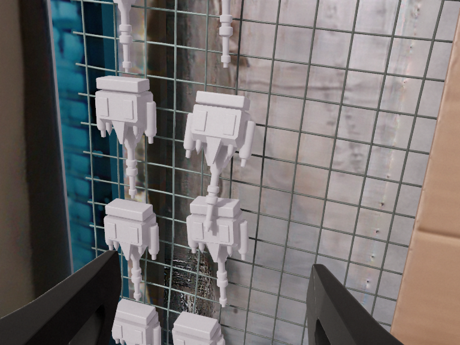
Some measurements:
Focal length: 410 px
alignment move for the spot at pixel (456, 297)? right by 10.9 centimetres, down by 6.6 centimetres
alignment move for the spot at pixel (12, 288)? left by 13.9 centimetres, down by 11.1 centimetres
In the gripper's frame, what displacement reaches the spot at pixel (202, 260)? left by 2.2 centimetres, down by 12.2 centimetres, forward by 13.9 centimetres
